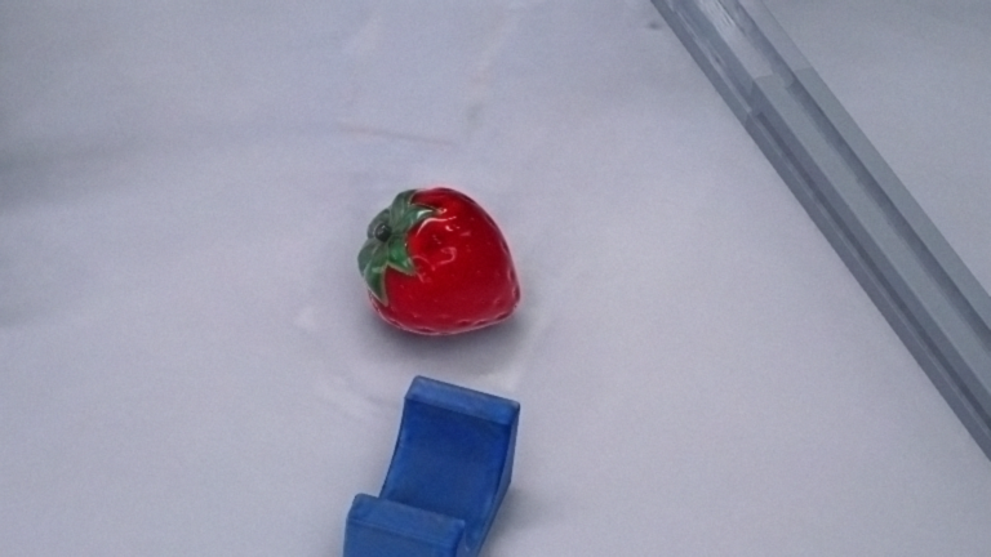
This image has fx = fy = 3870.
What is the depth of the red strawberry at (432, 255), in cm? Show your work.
True span: about 4.2 cm
Endpoints: (410, 189), (458, 332)
Span in pixels = sqrt((458 - 410)^2 + (332 - 189)^2) = 151 px
Depth = focal length * true span / span in pixels = 3870 * 4.2 / 151 = 107.6 cm
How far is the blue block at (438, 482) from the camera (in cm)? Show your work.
True span: about 3.1 cm
Endpoints: (391, 461), (498, 509)
Span in pixels = sqrt((498 - 391)^2 + (509 - 461)^2) = 117 px
Depth = focal length * true span / span in pixels = 3870 * 3.1 / 117 = 102.5 cm
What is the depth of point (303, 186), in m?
1.133
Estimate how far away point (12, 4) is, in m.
1.189
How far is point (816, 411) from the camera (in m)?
1.076
